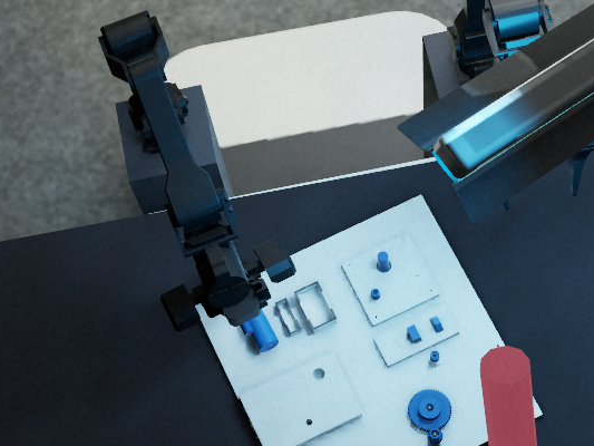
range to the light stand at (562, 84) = 179 cm
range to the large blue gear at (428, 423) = 228 cm
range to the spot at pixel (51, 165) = 345 cm
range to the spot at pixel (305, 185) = 245 cm
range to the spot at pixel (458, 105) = 179 cm
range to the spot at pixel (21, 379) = 237 cm
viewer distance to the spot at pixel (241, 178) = 308 cm
